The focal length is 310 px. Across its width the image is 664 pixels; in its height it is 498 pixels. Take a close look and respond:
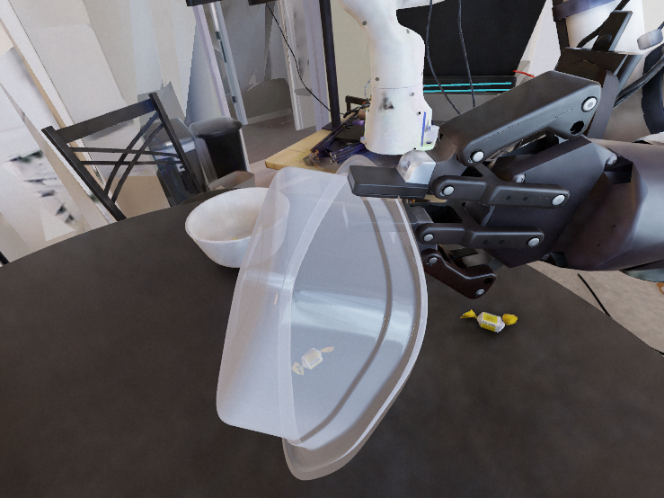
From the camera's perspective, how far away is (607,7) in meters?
0.252

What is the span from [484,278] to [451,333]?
0.621ft

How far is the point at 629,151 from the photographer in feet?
0.511

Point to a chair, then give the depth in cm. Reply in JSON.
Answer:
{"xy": [123, 114], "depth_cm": 106.2}

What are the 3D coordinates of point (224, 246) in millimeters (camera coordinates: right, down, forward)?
(-149, -8, 405)

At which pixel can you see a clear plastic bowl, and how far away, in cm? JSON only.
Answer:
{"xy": [318, 391], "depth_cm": 14.2}

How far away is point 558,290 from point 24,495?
1.902 ft

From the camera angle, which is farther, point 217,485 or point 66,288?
point 66,288

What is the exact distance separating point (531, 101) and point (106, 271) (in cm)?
59.7

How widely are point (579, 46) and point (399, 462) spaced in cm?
35.8

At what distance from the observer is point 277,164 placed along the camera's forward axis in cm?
82.0

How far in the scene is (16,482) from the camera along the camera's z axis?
0.274 m

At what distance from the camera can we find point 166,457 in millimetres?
284

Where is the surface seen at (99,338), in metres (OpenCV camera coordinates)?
(-0.304, 0.111, 0.389)

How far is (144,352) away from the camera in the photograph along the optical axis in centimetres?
36.8

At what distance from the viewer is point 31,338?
15.55 inches

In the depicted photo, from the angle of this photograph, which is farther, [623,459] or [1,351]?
[1,351]

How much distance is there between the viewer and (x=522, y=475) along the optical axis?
0.869ft

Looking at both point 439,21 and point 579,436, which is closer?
point 579,436
